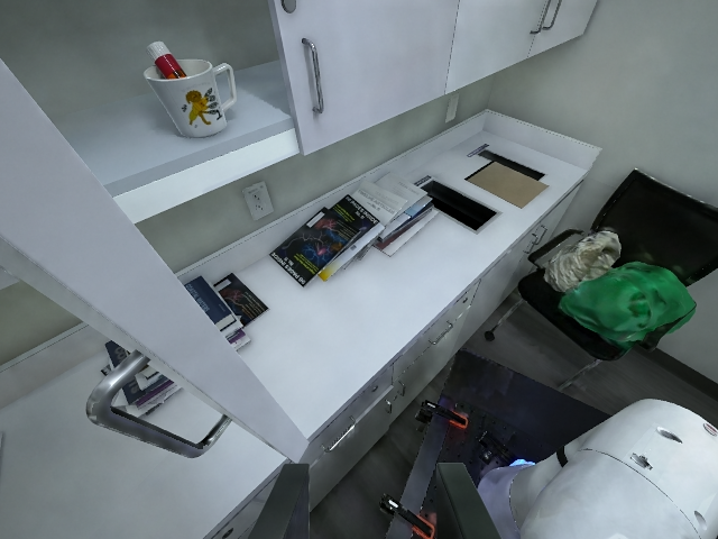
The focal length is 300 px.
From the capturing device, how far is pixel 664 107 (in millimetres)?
1077

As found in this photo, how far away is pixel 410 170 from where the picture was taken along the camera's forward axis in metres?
1.40

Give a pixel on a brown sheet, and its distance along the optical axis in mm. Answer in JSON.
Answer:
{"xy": [491, 181], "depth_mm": 1327}

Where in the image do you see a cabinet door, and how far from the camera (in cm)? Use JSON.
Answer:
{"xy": [502, 268], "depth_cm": 119.6}

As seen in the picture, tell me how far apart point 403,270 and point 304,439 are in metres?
0.80

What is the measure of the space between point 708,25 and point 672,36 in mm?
84

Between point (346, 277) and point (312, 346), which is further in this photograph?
point (346, 277)

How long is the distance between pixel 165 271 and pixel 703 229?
1.71m

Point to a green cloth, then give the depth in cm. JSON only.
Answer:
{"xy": [631, 291], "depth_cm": 103.0}

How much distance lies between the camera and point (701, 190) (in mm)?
1115

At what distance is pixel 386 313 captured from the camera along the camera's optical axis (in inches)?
35.87

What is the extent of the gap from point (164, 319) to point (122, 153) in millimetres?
535

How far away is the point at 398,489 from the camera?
52.07 inches

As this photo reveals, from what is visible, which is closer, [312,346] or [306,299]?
[312,346]

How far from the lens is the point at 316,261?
102.3cm

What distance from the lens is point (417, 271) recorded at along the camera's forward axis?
101.3 cm

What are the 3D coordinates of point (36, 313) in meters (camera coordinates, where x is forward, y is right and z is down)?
(0.743, -0.746, 0.103)

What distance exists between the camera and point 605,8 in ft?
3.50

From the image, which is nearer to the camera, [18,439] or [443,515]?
[443,515]

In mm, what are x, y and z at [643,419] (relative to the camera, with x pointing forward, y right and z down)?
(310, 309, 163)
